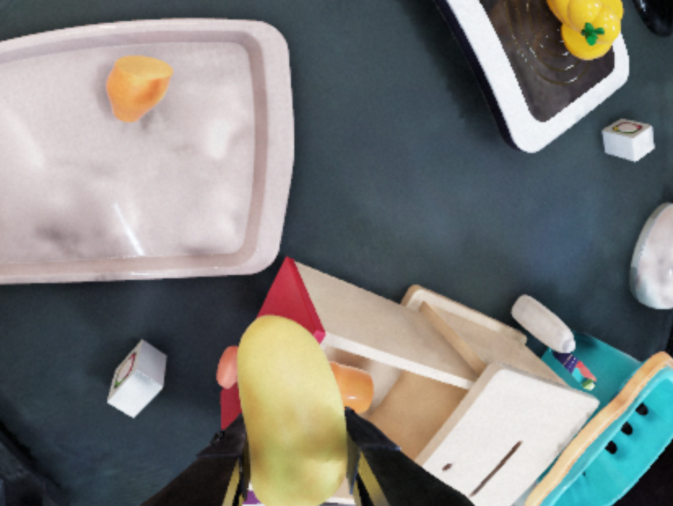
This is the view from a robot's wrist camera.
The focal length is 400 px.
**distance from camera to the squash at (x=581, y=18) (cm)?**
17.3 cm

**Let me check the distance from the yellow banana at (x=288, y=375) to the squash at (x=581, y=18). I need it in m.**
0.237 m

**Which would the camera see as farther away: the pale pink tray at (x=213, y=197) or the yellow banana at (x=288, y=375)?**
the pale pink tray

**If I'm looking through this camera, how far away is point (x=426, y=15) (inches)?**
8.9 in

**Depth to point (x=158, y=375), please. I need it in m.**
0.228 m

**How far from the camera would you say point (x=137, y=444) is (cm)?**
27.6 cm

